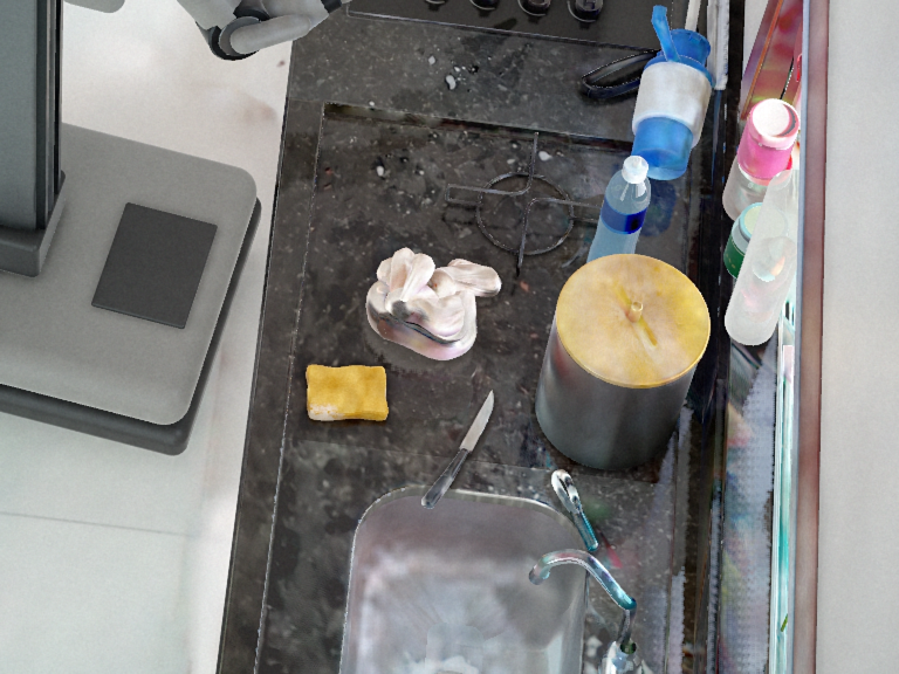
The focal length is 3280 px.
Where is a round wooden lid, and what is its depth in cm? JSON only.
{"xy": [631, 338], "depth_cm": 404.6}
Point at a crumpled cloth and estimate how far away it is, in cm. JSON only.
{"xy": [446, 317], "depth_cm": 422.4}
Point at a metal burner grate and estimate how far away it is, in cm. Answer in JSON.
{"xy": [447, 190], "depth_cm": 435.9}
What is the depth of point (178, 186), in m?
5.187
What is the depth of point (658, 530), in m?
4.158
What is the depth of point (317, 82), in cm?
444.4
